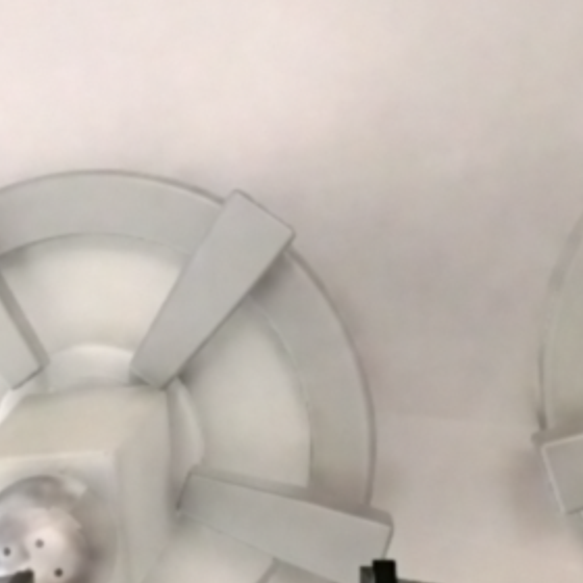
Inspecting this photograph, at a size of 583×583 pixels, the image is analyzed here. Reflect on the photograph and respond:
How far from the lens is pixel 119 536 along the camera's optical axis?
0.746ft

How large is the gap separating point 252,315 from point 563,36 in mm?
97

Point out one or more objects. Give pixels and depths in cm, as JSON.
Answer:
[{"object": "container", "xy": [86, 452], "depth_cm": 22.7}]

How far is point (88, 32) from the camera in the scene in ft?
0.945

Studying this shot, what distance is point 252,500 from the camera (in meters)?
0.275

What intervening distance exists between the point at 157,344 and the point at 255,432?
0.037 metres

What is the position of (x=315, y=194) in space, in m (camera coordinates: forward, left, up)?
(0.291, -0.006, 0.023)

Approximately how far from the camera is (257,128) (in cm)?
29.0

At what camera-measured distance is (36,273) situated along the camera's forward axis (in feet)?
0.959

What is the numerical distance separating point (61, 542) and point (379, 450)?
0.107 metres

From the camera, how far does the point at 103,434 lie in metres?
0.239

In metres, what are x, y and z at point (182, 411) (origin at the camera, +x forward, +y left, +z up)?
(0.286, 0.026, -0.028)

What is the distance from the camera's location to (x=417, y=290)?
29.3cm

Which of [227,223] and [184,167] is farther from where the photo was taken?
[184,167]

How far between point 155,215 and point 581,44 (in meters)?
0.107

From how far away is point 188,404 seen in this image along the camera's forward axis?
0.286 meters

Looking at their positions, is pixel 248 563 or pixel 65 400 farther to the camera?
pixel 248 563
